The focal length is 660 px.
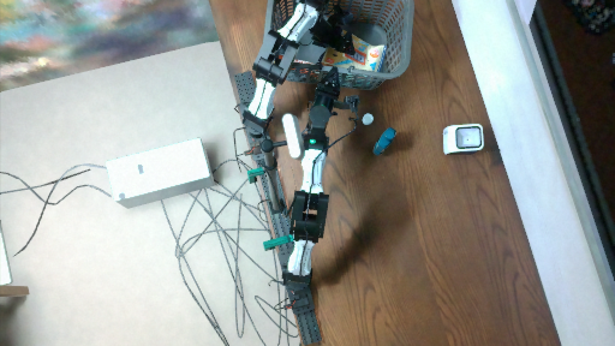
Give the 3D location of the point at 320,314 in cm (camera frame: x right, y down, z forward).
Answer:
(4.0, 44.4, 206.9)

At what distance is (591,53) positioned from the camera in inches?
63.77

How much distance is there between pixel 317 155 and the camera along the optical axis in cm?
180.4

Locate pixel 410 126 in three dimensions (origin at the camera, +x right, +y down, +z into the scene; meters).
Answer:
(0.343, -0.155, 2.197)

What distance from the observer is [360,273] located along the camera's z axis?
210.0 centimetres

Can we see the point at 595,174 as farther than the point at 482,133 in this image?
No

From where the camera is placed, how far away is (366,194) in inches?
84.53

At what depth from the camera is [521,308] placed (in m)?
2.111

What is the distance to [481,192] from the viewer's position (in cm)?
217.1

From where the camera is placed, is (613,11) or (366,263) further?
(366,263)

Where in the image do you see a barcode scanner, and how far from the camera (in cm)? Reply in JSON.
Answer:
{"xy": [467, 138], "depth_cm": 215.9}

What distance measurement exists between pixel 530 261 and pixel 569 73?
68.1cm

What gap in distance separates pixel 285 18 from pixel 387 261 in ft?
2.843

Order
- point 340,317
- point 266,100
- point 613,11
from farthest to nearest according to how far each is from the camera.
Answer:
point 340,317, point 266,100, point 613,11

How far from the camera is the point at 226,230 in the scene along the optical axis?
2821 mm

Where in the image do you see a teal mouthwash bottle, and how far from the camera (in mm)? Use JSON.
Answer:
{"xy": [381, 149], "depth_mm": 2085}

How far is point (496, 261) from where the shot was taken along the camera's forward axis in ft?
7.000

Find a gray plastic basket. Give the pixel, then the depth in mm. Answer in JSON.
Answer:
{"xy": [365, 29], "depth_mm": 2220}

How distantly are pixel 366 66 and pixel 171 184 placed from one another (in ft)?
3.135

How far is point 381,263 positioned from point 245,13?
0.952 meters
